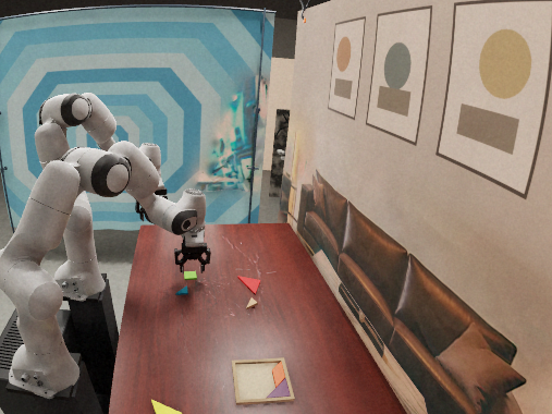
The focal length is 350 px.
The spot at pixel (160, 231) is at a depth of 1673 mm.
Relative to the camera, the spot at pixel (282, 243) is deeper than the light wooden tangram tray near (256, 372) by 757 mm.
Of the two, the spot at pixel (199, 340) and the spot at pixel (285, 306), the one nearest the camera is the spot at pixel (199, 340).
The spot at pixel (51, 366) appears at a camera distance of 702 mm.
